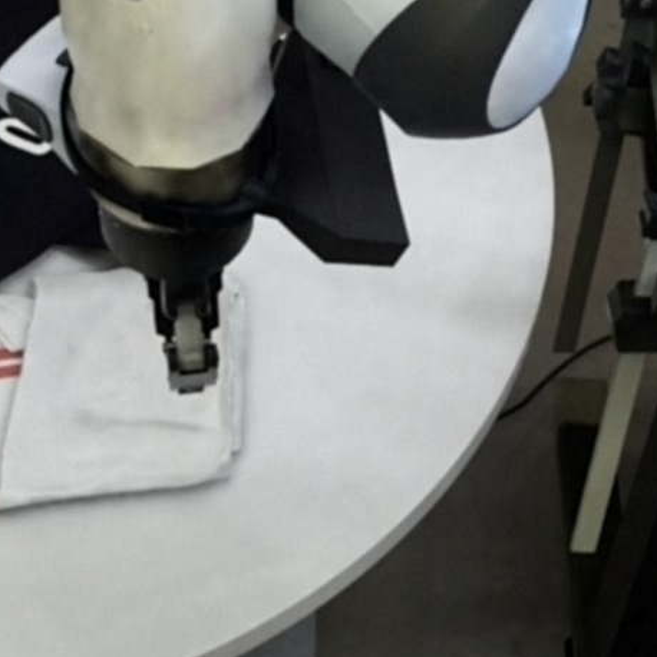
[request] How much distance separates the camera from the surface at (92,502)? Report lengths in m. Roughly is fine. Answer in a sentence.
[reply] The camera is separated from the surface at (92,502) by 1.04 metres.
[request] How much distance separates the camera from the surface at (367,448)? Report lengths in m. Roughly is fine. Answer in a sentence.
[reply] The camera is separated from the surface at (367,448) by 1.07 metres.
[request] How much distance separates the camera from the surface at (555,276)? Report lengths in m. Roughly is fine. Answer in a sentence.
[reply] The camera is separated from the surface at (555,276) by 2.13 metres.
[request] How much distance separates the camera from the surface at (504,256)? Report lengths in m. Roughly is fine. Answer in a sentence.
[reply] The camera is separated from the surface at (504,256) by 1.17 metres.
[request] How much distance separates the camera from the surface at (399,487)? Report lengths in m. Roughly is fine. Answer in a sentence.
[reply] The camera is separated from the surface at (399,487) by 1.05 metres.
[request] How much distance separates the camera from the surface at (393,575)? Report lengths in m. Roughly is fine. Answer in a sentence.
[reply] The camera is separated from the surface at (393,575) by 1.86 metres.
